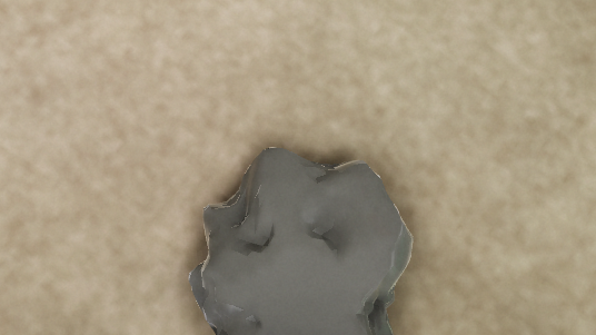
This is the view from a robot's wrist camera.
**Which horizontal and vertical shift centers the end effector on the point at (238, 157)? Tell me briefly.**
Shift 0.9 in to the left and 0.9 in up.

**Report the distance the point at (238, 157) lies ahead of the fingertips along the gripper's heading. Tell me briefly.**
Still 1.5 in.

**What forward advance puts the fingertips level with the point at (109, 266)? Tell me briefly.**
0.8 in more.

